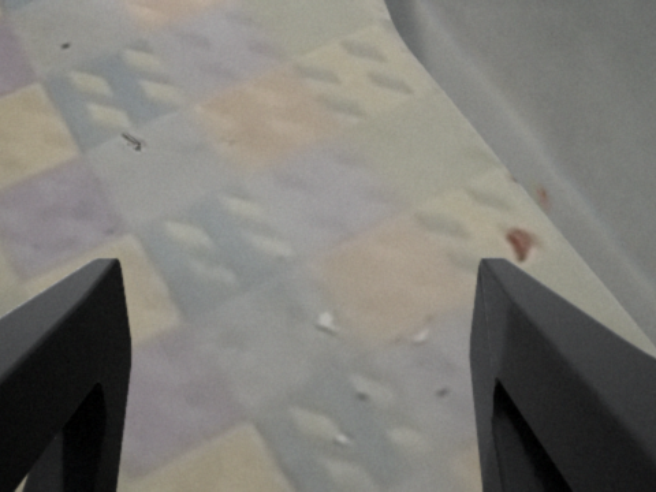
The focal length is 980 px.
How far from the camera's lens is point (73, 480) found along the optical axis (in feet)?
0.318

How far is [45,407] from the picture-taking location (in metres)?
0.081

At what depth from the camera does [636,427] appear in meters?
0.063

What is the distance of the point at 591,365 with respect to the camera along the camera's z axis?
7.4 centimetres

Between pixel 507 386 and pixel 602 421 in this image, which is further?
pixel 507 386

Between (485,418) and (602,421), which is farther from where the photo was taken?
(485,418)

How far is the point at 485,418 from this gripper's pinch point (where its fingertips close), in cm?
2.4

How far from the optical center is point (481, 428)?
0.107 m

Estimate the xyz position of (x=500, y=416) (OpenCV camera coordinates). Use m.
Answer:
(0.018, 0.017, 0.101)

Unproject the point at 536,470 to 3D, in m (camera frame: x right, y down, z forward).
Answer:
(0.021, 0.022, 0.098)

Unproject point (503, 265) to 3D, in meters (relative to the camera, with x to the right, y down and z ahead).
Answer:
(0.018, 0.002, 0.104)

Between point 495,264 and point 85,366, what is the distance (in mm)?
43

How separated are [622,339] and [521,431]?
0.077ft

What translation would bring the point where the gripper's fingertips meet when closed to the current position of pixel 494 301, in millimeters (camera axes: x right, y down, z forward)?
(20, -1, -13)

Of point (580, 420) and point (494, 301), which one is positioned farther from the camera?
point (494, 301)

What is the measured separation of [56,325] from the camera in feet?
0.275

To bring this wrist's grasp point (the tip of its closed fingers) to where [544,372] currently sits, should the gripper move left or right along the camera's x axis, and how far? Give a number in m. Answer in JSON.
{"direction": "right", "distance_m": 0.021}

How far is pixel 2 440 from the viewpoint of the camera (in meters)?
0.071

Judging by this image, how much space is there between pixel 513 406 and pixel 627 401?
3.4cm

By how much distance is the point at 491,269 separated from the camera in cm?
10.3

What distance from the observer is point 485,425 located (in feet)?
0.344

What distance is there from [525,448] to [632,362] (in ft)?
0.090
